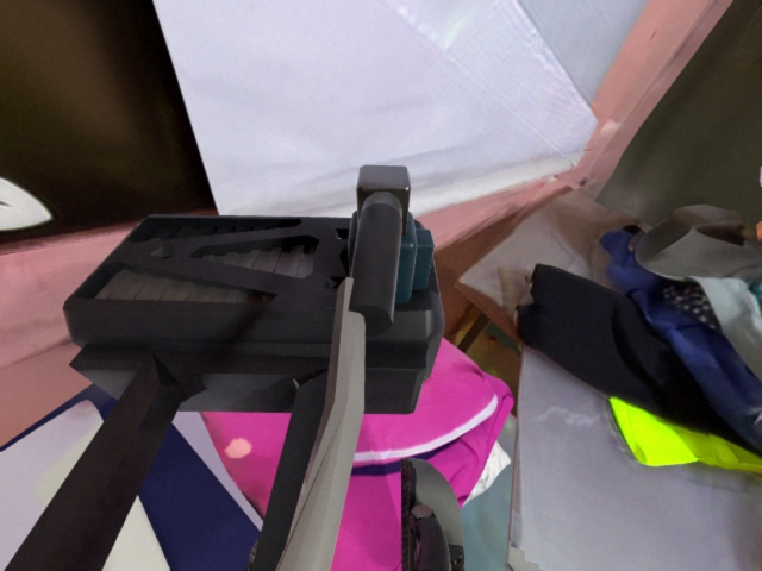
**Question:** Lateral offset, tool tip to the neon yellow garment located at (684, 446)? Use cm. Count right as positive.
**Answer:** 35

**Question:** The royal blue garment located at (687, 365) is to the right of the end effector, true? Answer yes or no.
**Answer:** Yes.

**Question:** Distance, please: fingertips to the black garment located at (610, 363). Use cm.
**Answer:** 37

**Question:** If we only count the gripper's forward direction, how far is the royal blue garment located at (687, 365) from the fingertips? Use cm.
**Answer:** 20

